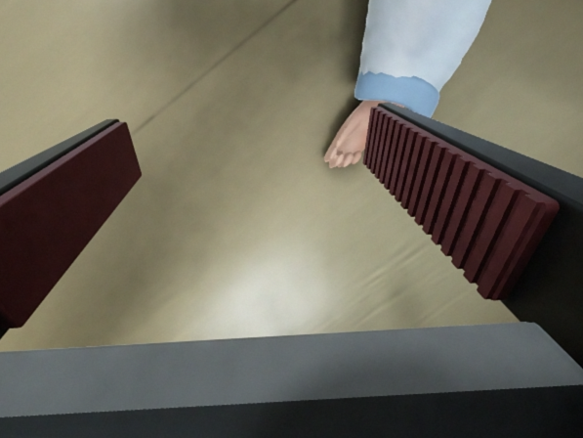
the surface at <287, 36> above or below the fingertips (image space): Above.
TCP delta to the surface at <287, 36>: Right: 1.1 inches / up: 1.4 inches / forward: 4.5 inches.
